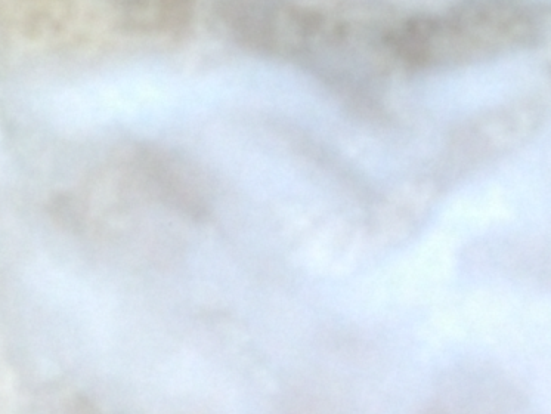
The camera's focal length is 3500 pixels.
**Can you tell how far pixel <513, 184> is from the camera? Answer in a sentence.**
In camera coordinates, pixel <513, 184> has a depth of 72.5cm.

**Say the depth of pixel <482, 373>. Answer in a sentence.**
The distance from the camera to pixel <482, 373> comes out to 71.9cm.

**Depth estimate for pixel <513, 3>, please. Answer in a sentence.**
The camera sees pixel <513, 3> at a depth of 73.5cm.

